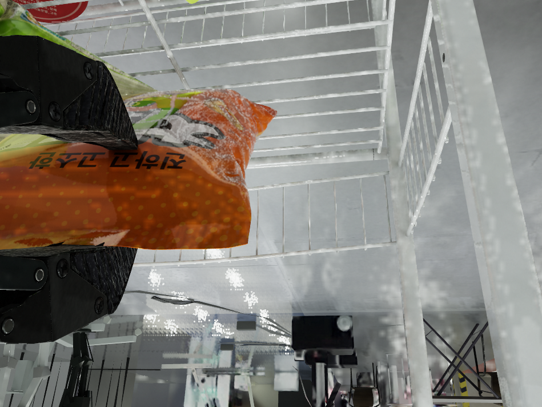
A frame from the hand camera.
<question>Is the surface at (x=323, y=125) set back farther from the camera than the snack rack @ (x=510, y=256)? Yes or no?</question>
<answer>Yes.</answer>
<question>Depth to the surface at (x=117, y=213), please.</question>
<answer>Roughly 174 mm.</answer>
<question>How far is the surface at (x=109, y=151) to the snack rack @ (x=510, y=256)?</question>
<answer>Roughly 162 mm.</answer>
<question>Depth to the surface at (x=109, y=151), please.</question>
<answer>Roughly 195 mm.</answer>
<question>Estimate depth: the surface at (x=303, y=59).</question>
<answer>Roughly 1200 mm.</answer>
